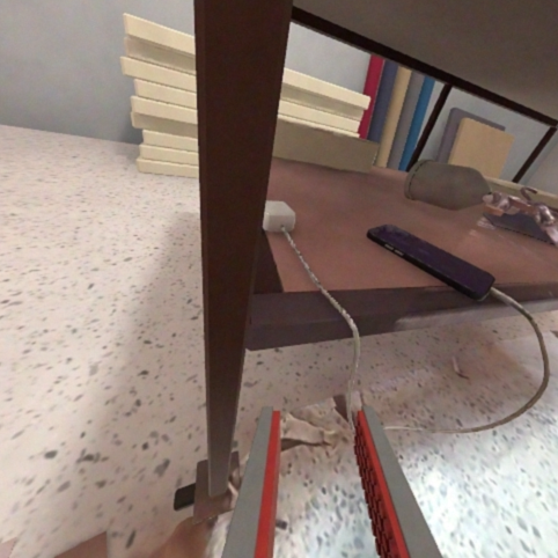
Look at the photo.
(1) Which is closer to your fingertips, the spot at pixel 221,350 or the charger cable at 544,355?
A) the charger cable at 544,355 B) the spot at pixel 221,350
Solution: B
(2) Still short of the spot at pixel 471,286 after the jaws advance 24 centimetres straight ahead?
A) No B) Yes
Solution: A
(3) Please report the left/right offset of the black smartphone at 412,246 from the gripper.
A) left by 14.3 centimetres B) right by 14.3 centimetres
Solution: B
